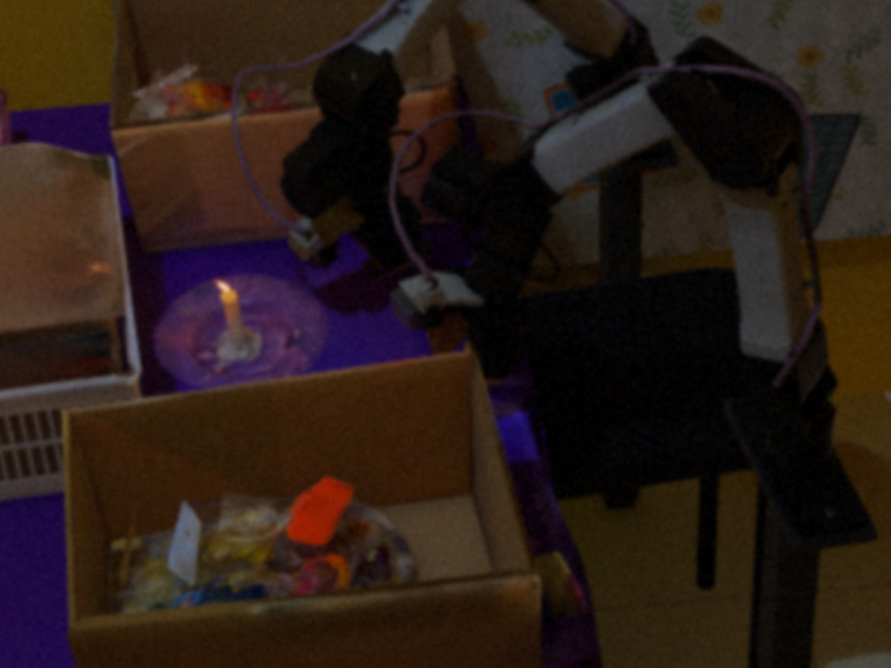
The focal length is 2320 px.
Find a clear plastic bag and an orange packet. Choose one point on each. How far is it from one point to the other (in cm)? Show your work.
Clear plastic bag: at (199, 526), depth ~ 218.5 cm
Orange packet: at (308, 533), depth ~ 217.1 cm
Offset across the image ~ 10.2 cm
Depth offset = 218.5 - 217.1 = 1.4 cm
Distance = sqrt(offset across the image**2 + depth offset**2) = sqrt(10.2**2 + 1.4**2) = 10.3 cm
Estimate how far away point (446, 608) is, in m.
1.96
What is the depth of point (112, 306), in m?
2.38
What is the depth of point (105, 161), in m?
2.59
